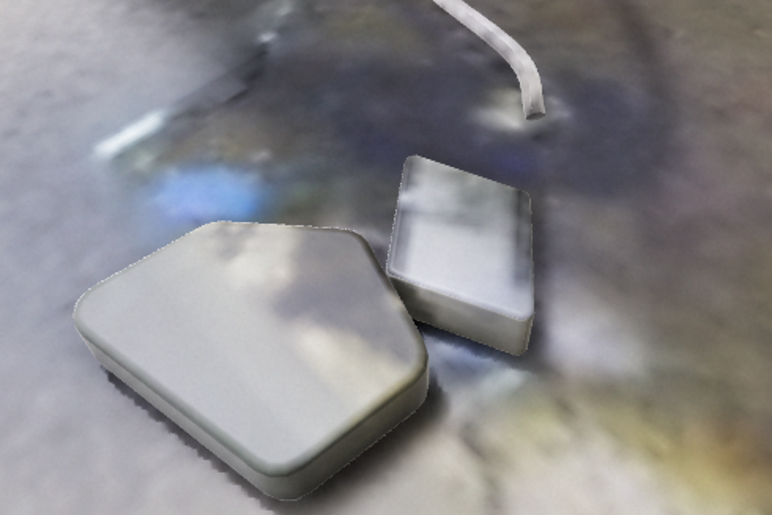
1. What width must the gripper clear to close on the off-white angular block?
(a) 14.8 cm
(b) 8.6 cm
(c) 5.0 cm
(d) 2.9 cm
b
